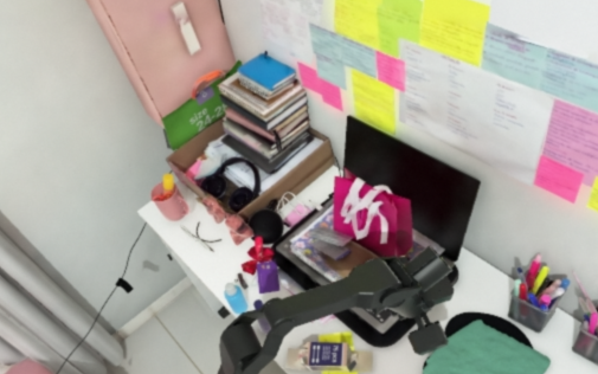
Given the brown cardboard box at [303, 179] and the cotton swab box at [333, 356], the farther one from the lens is the brown cardboard box.
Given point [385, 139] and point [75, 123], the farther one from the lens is point [75, 123].
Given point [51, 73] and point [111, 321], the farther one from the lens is point [111, 321].
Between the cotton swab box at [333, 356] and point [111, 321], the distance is 127 cm.
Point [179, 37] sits 149 cm from the camera.
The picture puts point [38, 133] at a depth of 149 cm.
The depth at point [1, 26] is 130 cm.
